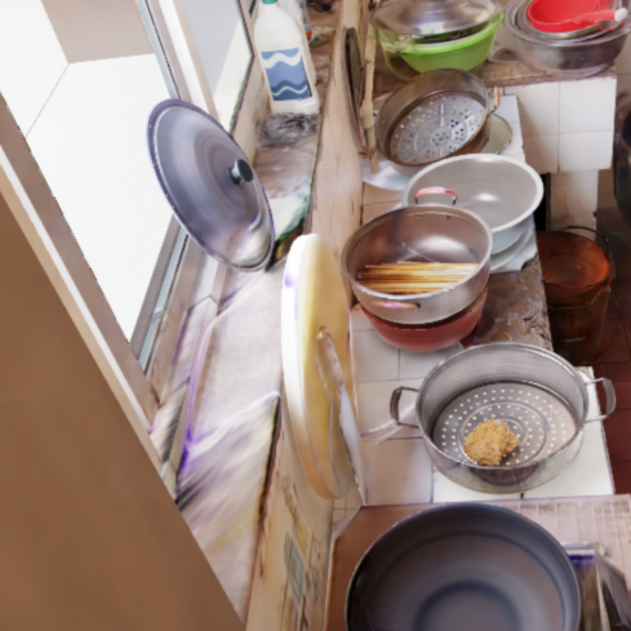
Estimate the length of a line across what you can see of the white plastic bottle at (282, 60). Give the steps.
Real size ≈ 8.9 cm
Opposite edges: (261, 65), (308, 55)
Size in the image = √((308 - 261)² + (65 - 55)²) = 48 px
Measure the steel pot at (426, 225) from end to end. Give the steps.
Real size ≈ 29.2 cm
Opposite edges: (357, 298), (486, 223)
Size in the image = √((486 - 357)² + (298 - 223)²) = 149 px
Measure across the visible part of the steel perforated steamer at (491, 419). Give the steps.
Real size ≈ 30.7 cm
Opposite edges: (437, 469), (561, 356)
Size in the image = √((561 - 437)² + (469 - 356)²) = 168 px
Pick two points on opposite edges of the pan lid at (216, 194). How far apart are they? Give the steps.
Real size ≈ 27.8 cm
Opposite edges: (156, 104), (264, 266)
Size in the image = √((264 - 156)² + (266 - 104)²) = 195 px
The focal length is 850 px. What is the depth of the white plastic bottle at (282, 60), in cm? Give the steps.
Distance from the camera = focal length × real size / size in the image = 850 × 8.9 / 48 = 157.6 cm
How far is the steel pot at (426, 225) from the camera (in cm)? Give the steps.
Distance from the camera = focal length × real size / size in the image = 850 × 29.2 / 149 = 166.6 cm
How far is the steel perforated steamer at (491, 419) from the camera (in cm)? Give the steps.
Distance from the camera = focal length × real size / size in the image = 850 × 30.7 / 168 = 155.3 cm
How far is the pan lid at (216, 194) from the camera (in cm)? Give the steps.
Distance from the camera = focal length × real size / size in the image = 850 × 27.8 / 195 = 121.2 cm
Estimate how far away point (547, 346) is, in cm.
169.0
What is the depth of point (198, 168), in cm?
121.5
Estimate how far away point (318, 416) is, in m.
1.279
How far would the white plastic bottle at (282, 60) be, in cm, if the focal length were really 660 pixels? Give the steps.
Distance from the camera = focal length × real size / size in the image = 660 × 8.9 / 48 = 122.4 cm
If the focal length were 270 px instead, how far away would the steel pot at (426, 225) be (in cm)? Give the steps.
Distance from the camera = focal length × real size / size in the image = 270 × 29.2 / 149 = 52.9 cm
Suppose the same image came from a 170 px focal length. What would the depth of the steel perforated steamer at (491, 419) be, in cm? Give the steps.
Distance from the camera = focal length × real size / size in the image = 170 × 30.7 / 168 = 31.1 cm
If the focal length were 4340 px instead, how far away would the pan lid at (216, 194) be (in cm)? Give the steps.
Distance from the camera = focal length × real size / size in the image = 4340 × 27.8 / 195 = 618.7 cm
